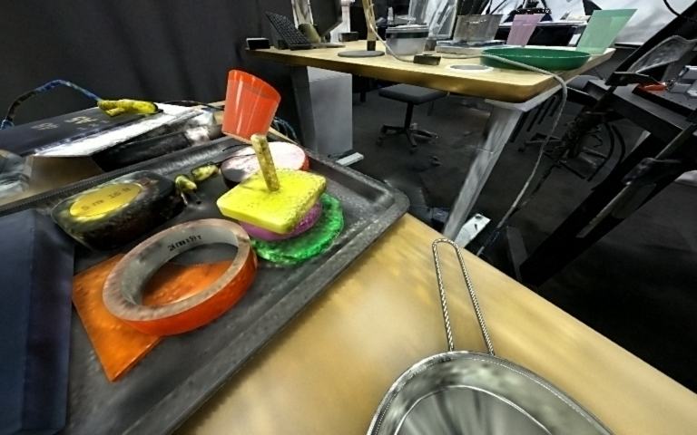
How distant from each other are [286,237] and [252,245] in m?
0.03

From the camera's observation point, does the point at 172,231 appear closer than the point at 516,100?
Yes

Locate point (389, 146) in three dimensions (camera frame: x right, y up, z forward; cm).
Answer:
(40.4, 69.7, 199.7)

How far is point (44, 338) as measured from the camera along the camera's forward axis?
0.12m

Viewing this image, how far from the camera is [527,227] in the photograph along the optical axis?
3.869 feet

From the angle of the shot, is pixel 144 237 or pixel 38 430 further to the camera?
pixel 144 237

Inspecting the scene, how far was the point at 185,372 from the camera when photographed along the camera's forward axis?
0.402ft

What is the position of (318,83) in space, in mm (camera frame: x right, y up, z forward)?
(-213, 938, 1430)

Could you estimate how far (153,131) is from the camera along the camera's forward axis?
0.34 m

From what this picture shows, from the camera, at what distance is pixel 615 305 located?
0.85 metres

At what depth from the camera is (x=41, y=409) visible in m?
0.10

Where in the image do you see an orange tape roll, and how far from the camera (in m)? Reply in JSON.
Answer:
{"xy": [204, 231], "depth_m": 0.183}

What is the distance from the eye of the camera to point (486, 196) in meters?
1.40

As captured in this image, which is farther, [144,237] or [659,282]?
[659,282]

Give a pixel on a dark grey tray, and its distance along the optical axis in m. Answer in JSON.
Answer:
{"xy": [152, 381], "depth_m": 0.120}

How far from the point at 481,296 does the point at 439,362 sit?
0.07 m

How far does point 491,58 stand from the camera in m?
0.41

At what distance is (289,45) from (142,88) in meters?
0.69

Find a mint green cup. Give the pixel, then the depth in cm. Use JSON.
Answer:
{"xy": [598, 26], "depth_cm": 49.4}

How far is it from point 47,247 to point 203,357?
0.538 ft
